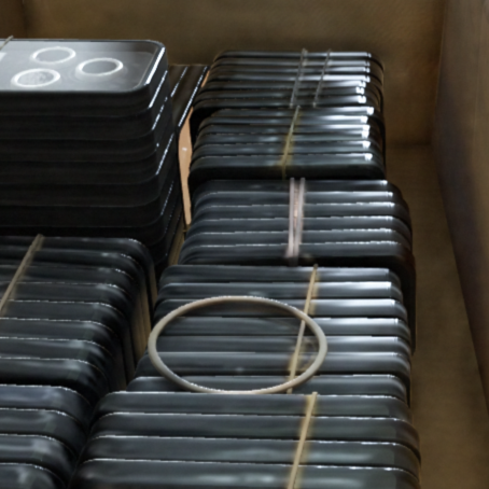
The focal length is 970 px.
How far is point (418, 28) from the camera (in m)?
0.478
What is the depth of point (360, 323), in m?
0.302
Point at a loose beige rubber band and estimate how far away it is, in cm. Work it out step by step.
Pixel: (296, 381)
Edges: (147, 345), (327, 345)
Size in the image = 327 - 147 = 180 px
Actual size: about 5.3 cm
Depth = focal length * actual size / size in the image = 970 * 5.3 / 180 = 28.6 cm
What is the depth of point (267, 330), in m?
0.298
